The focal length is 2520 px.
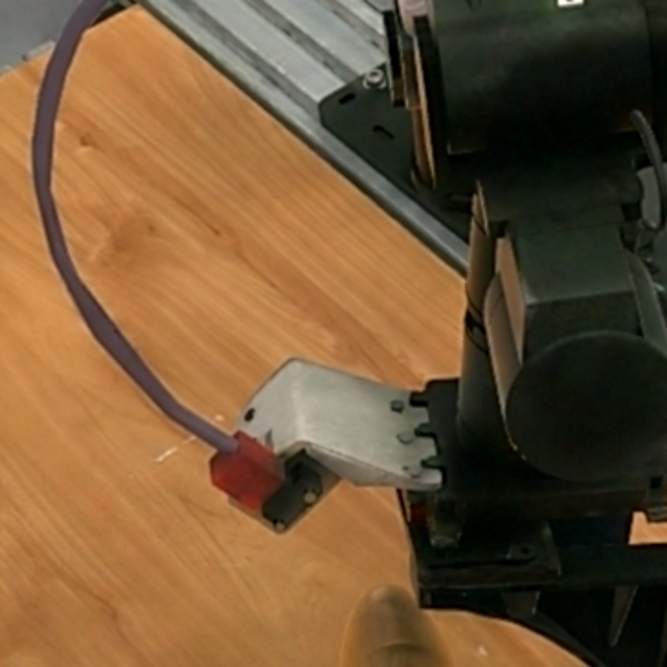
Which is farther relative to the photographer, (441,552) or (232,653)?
(232,653)

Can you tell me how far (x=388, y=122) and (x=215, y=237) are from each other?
114 millimetres

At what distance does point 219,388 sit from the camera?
1.217m

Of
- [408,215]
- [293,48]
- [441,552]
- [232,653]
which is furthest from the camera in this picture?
[293,48]

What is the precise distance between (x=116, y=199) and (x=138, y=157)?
33 millimetres

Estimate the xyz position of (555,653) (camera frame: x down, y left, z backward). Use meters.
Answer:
(0.139, -0.096, -1.089)

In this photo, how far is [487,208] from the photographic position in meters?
0.805

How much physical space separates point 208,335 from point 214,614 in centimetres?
17.3

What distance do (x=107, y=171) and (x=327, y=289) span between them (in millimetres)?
153

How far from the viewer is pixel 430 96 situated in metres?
0.808

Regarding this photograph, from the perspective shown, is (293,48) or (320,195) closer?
(320,195)

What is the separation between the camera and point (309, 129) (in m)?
1.341

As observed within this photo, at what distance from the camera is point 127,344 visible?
85.3cm

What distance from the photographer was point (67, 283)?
0.837 meters

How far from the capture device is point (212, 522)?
1159 millimetres

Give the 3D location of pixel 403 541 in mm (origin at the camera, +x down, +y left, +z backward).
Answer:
(94, -32, -1140)

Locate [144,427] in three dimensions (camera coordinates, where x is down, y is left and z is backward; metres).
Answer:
(0.045, 0.090, -1.204)

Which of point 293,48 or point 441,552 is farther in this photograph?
point 293,48

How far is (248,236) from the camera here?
128.8 centimetres

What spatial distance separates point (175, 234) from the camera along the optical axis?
129.4 cm

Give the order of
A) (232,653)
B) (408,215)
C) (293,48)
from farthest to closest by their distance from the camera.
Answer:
(293,48) > (408,215) > (232,653)

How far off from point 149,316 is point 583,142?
1.509 feet

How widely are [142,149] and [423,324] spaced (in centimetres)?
20.4
